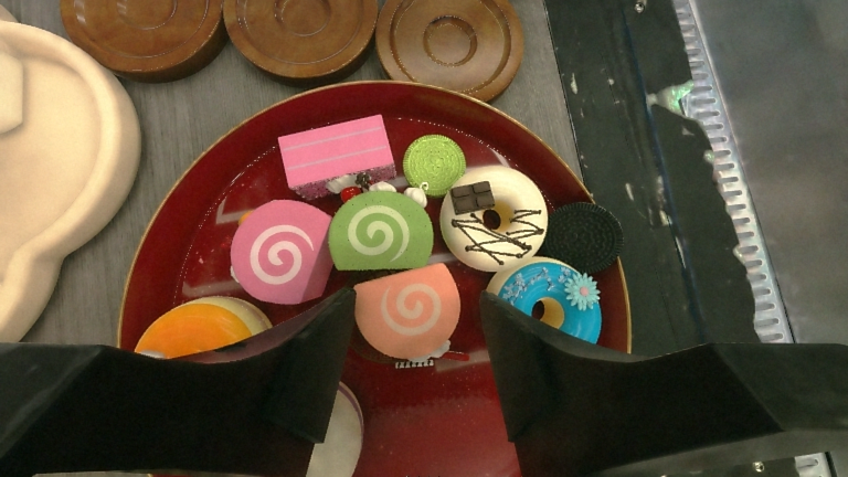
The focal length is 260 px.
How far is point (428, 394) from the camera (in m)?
0.171
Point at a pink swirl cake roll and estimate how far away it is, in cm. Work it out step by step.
Location: (274, 260)
Edge pixels: (277, 200), (277, 303)
Apparent size = 303 - 200 = 103 px
Physical size ≈ 5.8 cm
Distance = focal length · physical size / apparent size = 260 · 5.8 / 103 = 14.6 cm
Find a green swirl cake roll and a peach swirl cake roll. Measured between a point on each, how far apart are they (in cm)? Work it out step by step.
Green swirl cake roll: pixel (381, 236), depth ≈ 14.6 cm
Peach swirl cake roll: pixel (422, 319), depth ≈ 14.2 cm
Offset in the image plane ≈ 5.1 cm
Depth offset = 14.6 - 14.2 = 0.4 cm
Distance = √(offset in the image plane² + depth offset²) = √(5.1² + 0.4²) = 5.1 cm
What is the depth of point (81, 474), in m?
0.162
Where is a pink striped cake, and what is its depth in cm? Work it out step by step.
Location: (314, 172)
Edge pixels: (286, 175), (390, 152)
Apparent size = √((390 - 286)² + (175 - 152)²) = 107 px
Physical size ≈ 6.5 cm
Distance = focal length · physical size / apparent size = 260 · 6.5 / 107 = 15.8 cm
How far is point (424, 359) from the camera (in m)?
0.147
